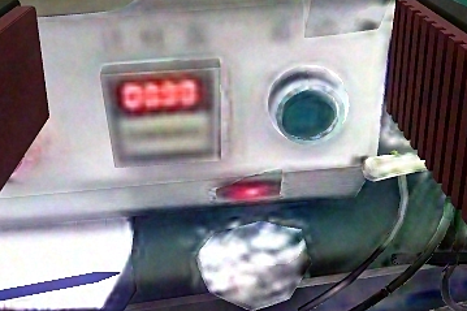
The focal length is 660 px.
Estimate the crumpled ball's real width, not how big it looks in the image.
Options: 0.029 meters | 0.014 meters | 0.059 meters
0.059 meters
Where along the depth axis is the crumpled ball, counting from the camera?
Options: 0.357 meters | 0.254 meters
0.357 meters
